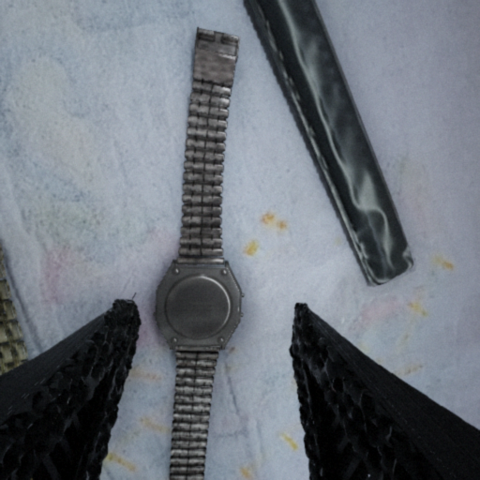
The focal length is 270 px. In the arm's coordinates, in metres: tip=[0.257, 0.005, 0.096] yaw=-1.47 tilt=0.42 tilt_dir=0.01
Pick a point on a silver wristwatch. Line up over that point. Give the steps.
Silver wristwatch: at (211, 305)
Going straight down, the gripper lands at: (215, 304)
Error right in the picture ≈ -0.002 m
Error up in the picture ≈ -0.001 m
Picture right, in the arm's axes = (cos(yaw), sin(yaw)) = (cos(-1.47), sin(-1.47)) = (0.101, -0.995)
Picture up, in the arm's axes = (-sin(yaw), cos(yaw)) = (0.995, 0.101)
Move = error right * picture right + error up * picture up = -0.002 * (0.101, -0.995) + (-0.001) * (0.995, 0.101) = (-0.001, 0.002) m
Target = tip + move = (0.257, 0.005) + (-0.001, 0.002) = (0.256, 0.007) m
Distance to move = sqrt((-0.001)^2 + 0.002^2) = 0.002 m
Already lined up (within 0.02 m)? 0.002 < 0.02, so yes
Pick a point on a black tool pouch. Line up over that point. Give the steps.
Black tool pouch: at (296, 32)
Going straight down, the gripper lands at: (215, 304)
Error right in the picture ≈ 0.023 m
Error up in the picture ≈ 0.103 m
Picture right, in the arm's axes = (cos(yaw), sin(yaw)) = (cos(-1.47), sin(-1.47)) = (0.101, -0.995)
Picture up, in the arm's axes = (-sin(yaw), cos(yaw)) = (0.995, 0.101)
Move = error right * picture right + error up * picture up = 0.023 * (0.101, -0.995) + 0.103 * (0.995, 0.101) = (0.105, -0.012) m
Target = tip + move = (0.257, 0.005) + (0.105, -0.012) = (0.362, -0.007) m
Distance to move = sqrt(0.105^2 + (-0.012)^2) = 0.106 m
Already lined up (within 0.02 m)? 0.106 >= 0.02, so no
